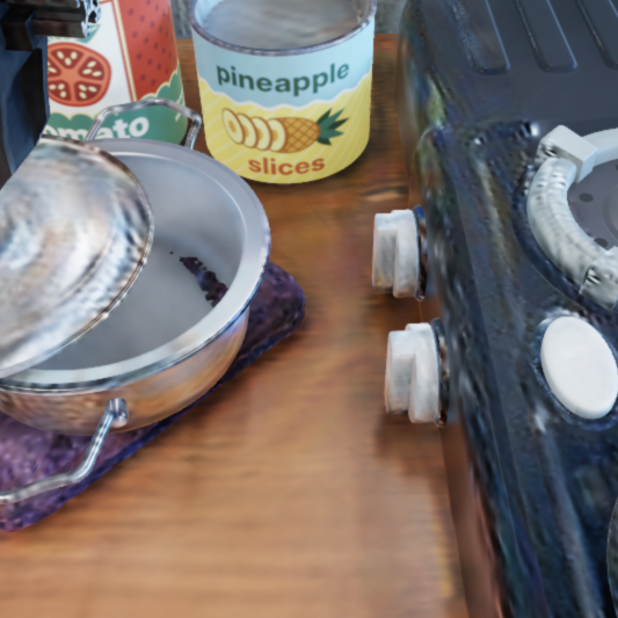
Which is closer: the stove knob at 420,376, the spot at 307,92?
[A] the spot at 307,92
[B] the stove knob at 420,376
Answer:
[B]
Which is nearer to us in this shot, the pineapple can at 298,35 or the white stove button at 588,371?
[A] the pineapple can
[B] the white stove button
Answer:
[B]
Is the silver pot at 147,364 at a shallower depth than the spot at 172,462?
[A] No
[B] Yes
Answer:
[B]
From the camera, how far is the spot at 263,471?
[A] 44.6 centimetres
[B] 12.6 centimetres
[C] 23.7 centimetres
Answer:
[C]
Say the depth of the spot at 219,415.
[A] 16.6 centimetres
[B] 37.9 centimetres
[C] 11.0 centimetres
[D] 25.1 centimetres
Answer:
[D]
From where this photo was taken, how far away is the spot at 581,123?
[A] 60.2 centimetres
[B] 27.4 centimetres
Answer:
[B]
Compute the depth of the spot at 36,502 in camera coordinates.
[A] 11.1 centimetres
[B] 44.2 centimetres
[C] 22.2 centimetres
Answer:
[C]
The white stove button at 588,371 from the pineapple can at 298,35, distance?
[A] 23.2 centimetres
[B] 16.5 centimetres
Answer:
[B]
